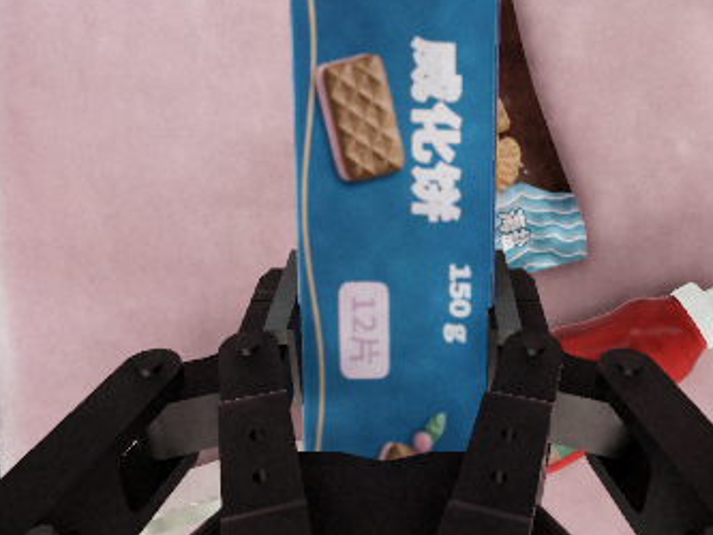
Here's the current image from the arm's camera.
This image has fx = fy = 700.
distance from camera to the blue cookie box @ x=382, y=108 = 5.8 in
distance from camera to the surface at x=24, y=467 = 4.8 in
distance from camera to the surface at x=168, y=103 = 17.2 in
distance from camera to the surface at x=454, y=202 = 5.9 in
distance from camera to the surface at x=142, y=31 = 16.9 in
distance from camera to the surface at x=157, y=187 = 17.8 in
